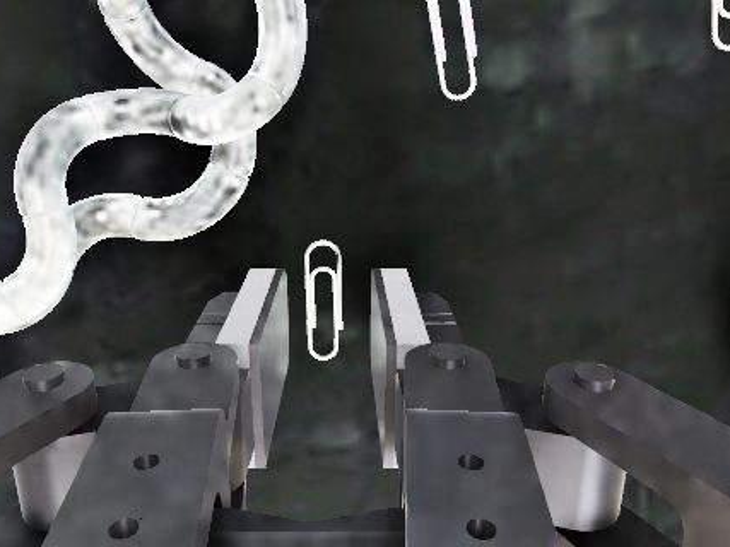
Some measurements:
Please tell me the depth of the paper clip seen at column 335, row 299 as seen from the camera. 5.7 in.
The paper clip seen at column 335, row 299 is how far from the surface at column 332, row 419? 1.2 in
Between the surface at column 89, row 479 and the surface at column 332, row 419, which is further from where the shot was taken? The surface at column 332, row 419, it's more distant.
